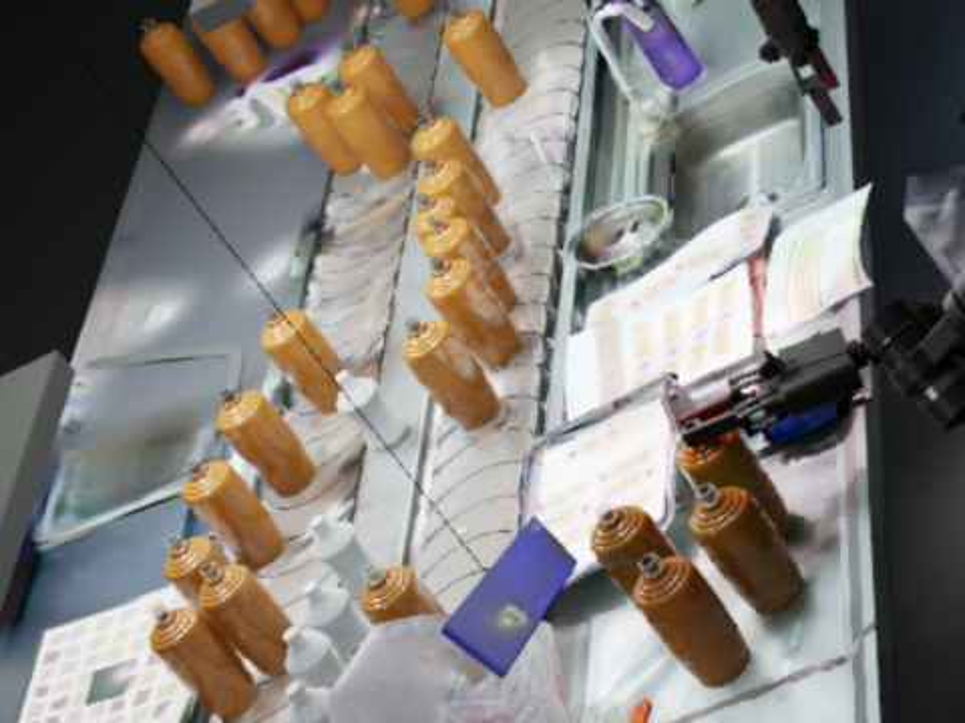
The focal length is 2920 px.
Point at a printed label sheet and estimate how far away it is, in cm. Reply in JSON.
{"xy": [652, 348], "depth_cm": 419.6}
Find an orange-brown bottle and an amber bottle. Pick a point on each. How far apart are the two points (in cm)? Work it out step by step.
Orange-brown bottle: pixel (228, 609), depth ≈ 396.7 cm
Amber bottle: pixel (443, 366), depth ≈ 419.5 cm
Offset in the image plane ≈ 43.1 cm
Depth offset = 419.5 − 396.7 = 22.8 cm
Total distance = √(offset in the image plane² + depth offset²) = √(43.1² + 22.8²) = 48.8 cm
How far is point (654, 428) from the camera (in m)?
3.947
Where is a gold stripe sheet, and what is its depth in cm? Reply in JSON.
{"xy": [819, 239], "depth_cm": 417.1}
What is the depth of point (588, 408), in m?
4.158
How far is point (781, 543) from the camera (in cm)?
356.8
